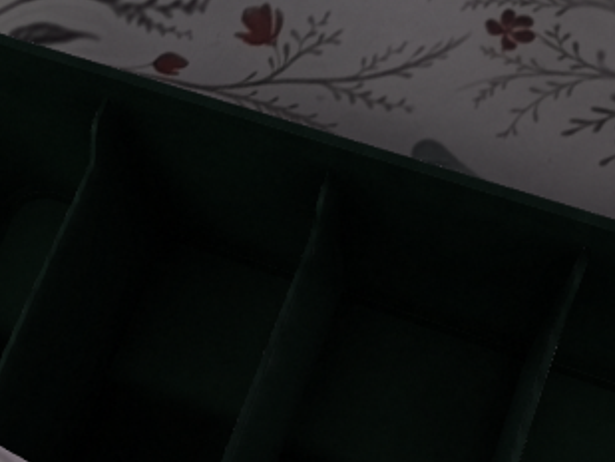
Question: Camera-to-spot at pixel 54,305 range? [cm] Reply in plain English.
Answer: Approximately 23.5 cm.

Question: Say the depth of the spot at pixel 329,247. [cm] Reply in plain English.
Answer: It's 24.2 cm away.

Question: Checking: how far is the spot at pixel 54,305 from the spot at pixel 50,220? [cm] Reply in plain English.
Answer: Roughly 7.4 cm in a straight line.

